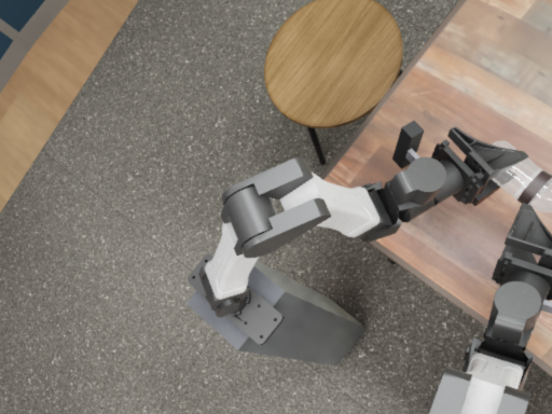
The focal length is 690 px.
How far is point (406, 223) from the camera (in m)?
1.291
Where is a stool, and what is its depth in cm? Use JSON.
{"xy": [341, 83], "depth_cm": 165.4}
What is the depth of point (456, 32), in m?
1.302
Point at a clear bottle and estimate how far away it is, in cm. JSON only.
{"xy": [524, 183], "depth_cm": 106.3}
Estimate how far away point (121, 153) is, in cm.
243.0
